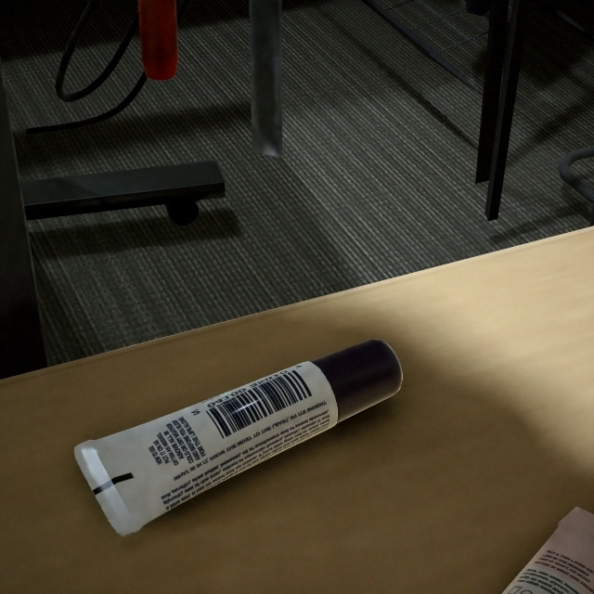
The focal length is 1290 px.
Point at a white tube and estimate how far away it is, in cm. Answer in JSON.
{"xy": [284, 399], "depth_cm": 31.6}
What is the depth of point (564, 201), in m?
1.879
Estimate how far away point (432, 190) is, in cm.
190.9
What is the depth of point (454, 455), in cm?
32.3
